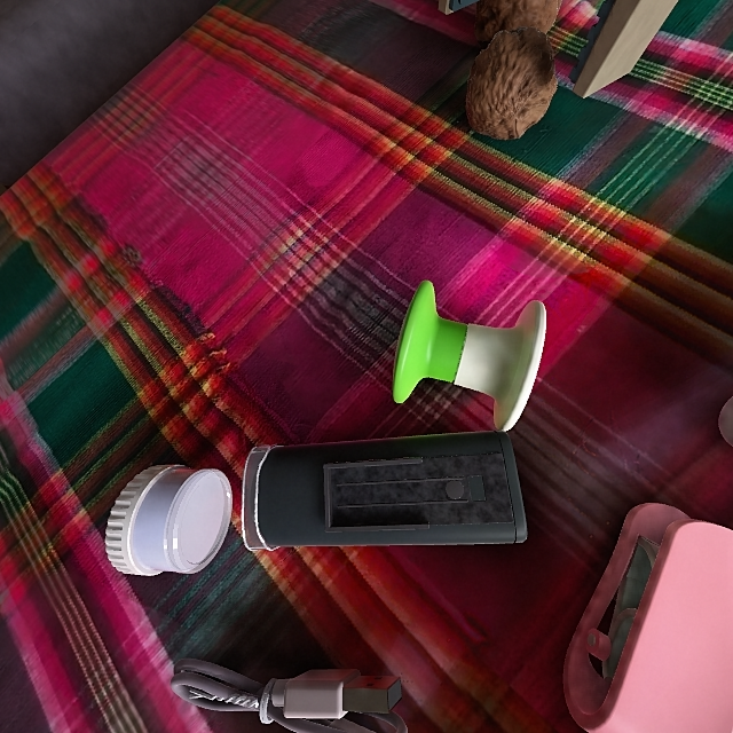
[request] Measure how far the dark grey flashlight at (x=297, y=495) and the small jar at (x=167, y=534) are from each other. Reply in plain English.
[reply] Straight-line distance, the dark grey flashlight at (x=297, y=495) to the small jar at (x=167, y=534): 33 mm.
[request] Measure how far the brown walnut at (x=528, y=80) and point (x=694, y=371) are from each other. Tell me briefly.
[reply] Straight-line distance, the brown walnut at (x=528, y=80) to point (x=694, y=371): 101 mm.
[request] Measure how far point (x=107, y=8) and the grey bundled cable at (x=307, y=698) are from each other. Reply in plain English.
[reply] Straight-line distance, point (x=107, y=8) to the grey bundled cable at (x=307, y=698): 1330 mm.
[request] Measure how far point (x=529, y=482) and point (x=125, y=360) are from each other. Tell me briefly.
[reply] Straight-line distance, point (x=529, y=482) to point (x=125, y=360): 152 mm.
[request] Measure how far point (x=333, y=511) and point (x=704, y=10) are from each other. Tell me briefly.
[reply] Straight-line distance, point (x=333, y=511) to point (x=704, y=10): 227 mm.
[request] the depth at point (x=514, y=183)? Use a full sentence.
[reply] The picture puts point (x=514, y=183) at a depth of 119 mm.
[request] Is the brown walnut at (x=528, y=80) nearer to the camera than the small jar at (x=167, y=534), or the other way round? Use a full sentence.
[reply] Checking the small jar at (x=167, y=534) against the brown walnut at (x=528, y=80), the one with less depth is the small jar.
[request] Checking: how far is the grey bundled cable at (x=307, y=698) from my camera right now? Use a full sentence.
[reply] The picture puts the grey bundled cable at (x=307, y=698) at a depth of 74 mm.
